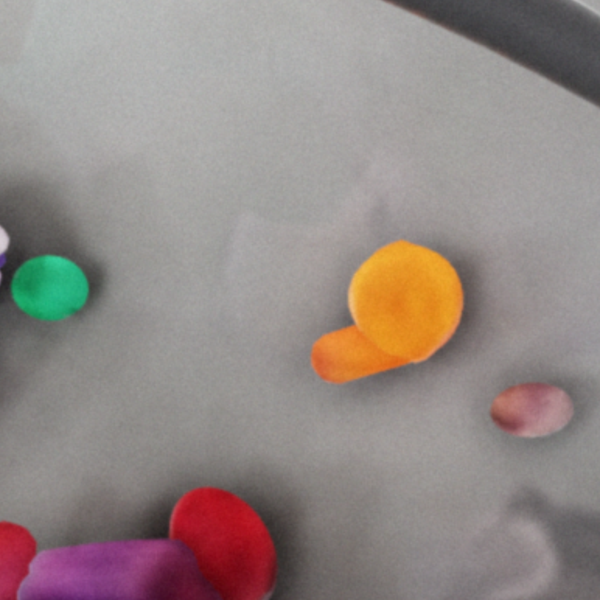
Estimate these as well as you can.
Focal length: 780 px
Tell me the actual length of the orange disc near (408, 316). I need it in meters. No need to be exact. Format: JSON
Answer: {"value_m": 0.02}
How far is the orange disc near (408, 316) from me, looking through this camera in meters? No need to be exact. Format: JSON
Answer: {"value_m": 0.10}
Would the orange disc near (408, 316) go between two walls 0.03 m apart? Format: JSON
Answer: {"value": true}
